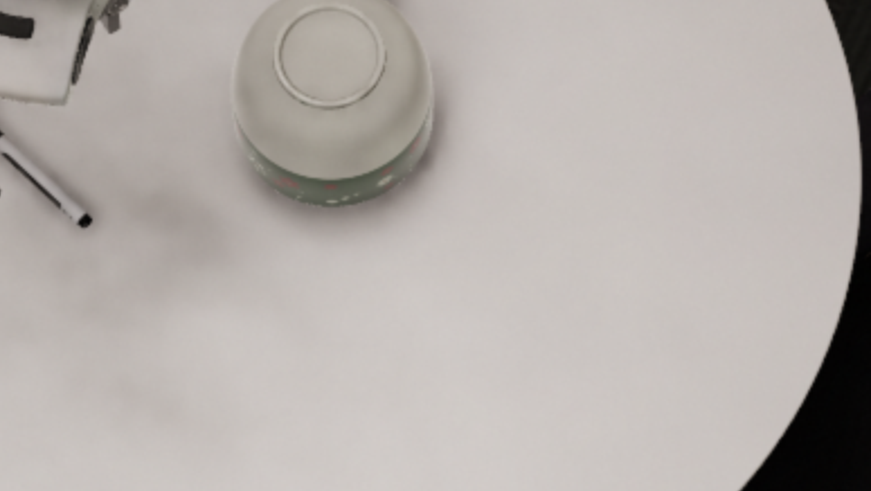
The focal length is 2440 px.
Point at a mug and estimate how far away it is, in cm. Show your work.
Pixel: (313, 61)
Opposite edges: (234, 120), (422, 42)
Size in pixels = √((422 - 234)² + (120 - 42)²) = 204 px
True size ≈ 11.6 cm
Distance = focal length · true size / size in pixels = 2440 · 11.6 / 204 = 138.7 cm
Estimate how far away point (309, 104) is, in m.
1.364
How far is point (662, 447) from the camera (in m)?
1.397
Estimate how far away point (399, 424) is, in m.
1.407
